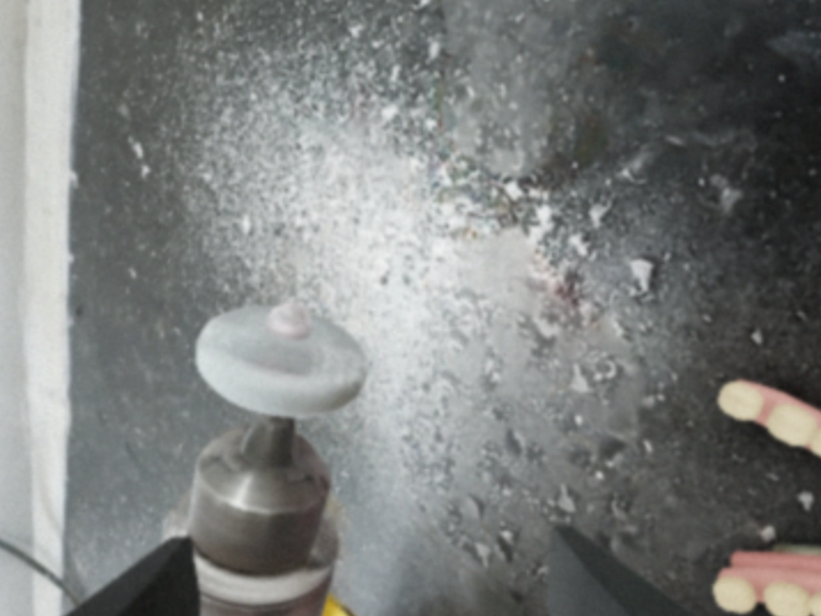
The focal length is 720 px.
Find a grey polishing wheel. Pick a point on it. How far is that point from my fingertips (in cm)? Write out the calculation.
Where the fingertips would meet: at (373, 563), depth ≈ 11.1 cm
Grey polishing wheel: at (265, 355), depth ≈ 13.2 cm
Forward = object depth - fingertip depth = 13.2 - 11.1 = 2.1 cm
Right of the fingertips ≈ -2.0 cm
Down from the fingertips ≈ -3.1 cm
Total distance = sqrt(forward^2 + right^2 + down^2) = sqrt(2.1^2 + (-2.0)^2 + (-3.1)^2) = 4.2 cm
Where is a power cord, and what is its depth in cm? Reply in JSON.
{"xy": [35, 566], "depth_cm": 52.0}
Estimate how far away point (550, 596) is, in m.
0.111
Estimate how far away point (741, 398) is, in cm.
17.8
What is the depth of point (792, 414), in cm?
17.1
